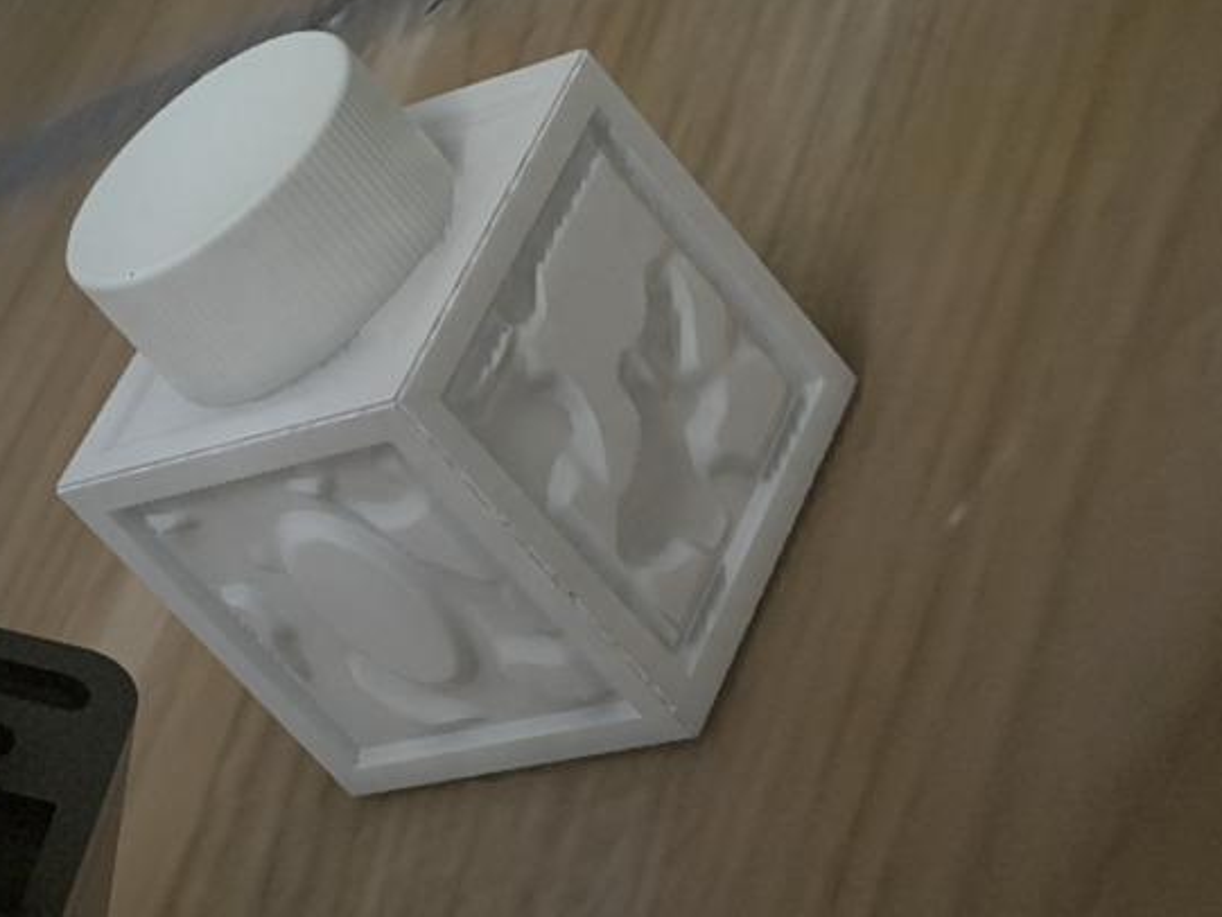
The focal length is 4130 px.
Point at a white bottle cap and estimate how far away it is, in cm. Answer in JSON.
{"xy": [315, 175], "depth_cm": 41.1}
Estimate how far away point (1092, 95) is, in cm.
47.1
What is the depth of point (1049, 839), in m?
0.379
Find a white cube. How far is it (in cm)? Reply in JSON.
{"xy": [671, 421], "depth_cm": 43.4}
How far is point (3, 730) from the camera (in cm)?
29.5
